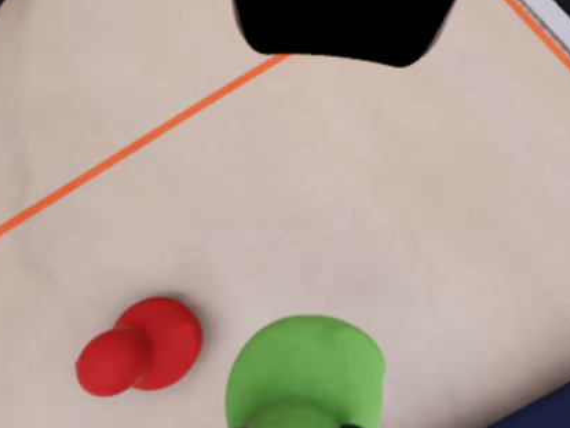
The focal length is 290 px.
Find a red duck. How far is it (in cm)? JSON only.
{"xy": [167, 344], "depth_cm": 13.5}
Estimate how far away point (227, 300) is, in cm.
16.0
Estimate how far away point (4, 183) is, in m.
0.165
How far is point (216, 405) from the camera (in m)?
0.153
